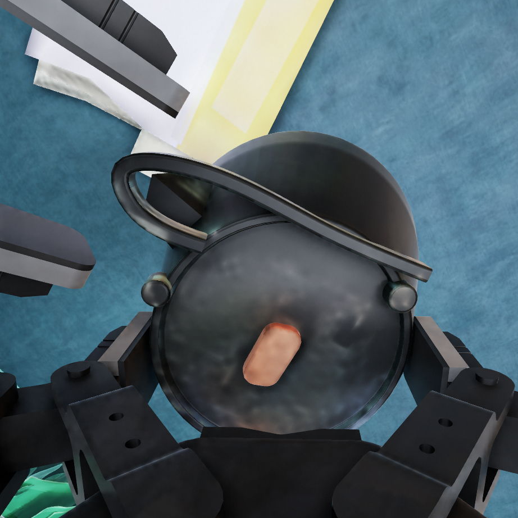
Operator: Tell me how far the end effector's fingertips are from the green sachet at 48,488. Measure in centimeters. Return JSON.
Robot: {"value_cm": 24.8}
